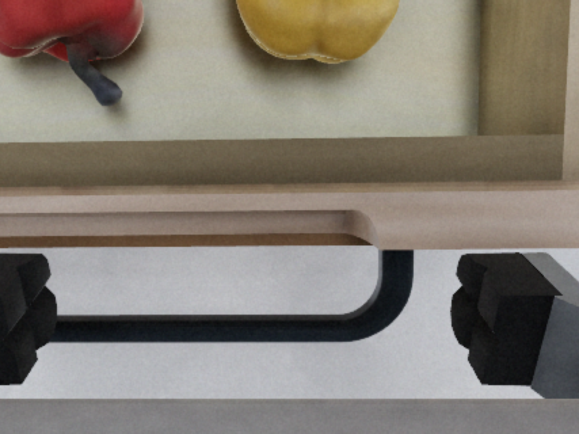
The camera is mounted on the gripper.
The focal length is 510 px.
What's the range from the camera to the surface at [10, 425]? 4.3 centimeters.
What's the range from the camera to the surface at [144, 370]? 30.6 centimeters.
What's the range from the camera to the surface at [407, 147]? 16.0 centimeters.
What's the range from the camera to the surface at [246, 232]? 15.4 centimeters.
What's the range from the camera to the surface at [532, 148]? 16.1 centimeters.
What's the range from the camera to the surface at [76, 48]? 18.6 centimeters.
